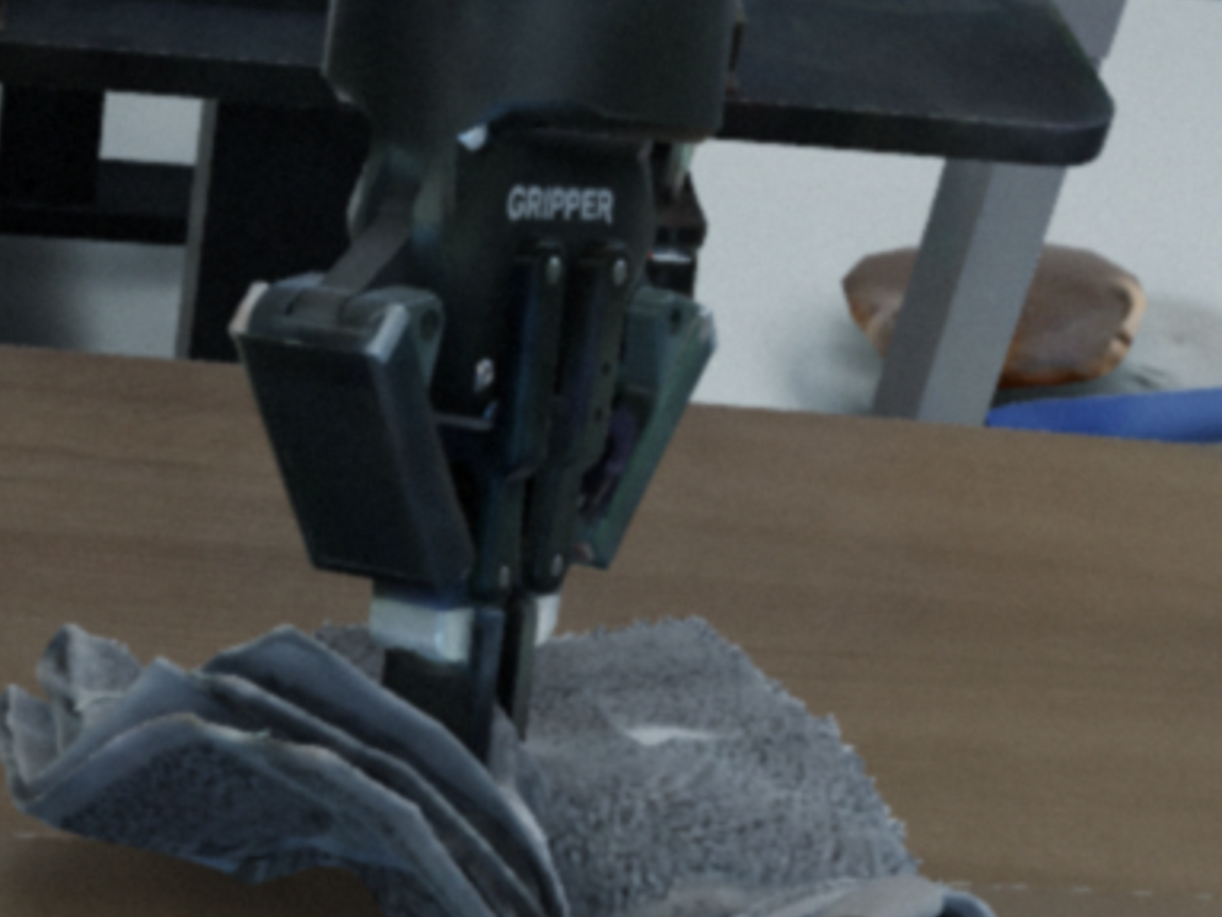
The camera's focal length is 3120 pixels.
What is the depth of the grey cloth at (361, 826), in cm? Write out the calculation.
Physical size ≈ 16.8 cm
Edge pixels: (50, 826), (902, 826)
Size in pixels = 902 − 50 = 852 px
Depth = focal length × physical size ÷ size in pixels = 3120 × 16.8 ÷ 852 = 61.5 cm
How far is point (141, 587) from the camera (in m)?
0.985
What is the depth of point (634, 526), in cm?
105.9
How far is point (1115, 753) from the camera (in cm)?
101.5
